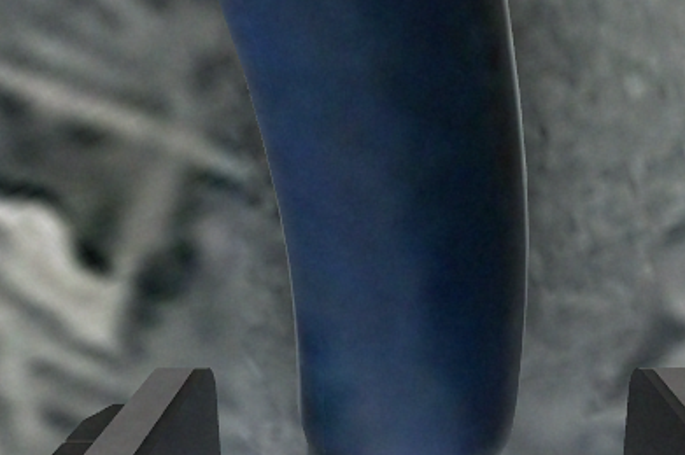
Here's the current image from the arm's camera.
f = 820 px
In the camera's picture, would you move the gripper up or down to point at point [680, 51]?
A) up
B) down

A

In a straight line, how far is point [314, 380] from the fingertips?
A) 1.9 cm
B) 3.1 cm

A

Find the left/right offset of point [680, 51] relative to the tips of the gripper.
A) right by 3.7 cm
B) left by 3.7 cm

A

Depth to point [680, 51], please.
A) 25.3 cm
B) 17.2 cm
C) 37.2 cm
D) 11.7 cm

D

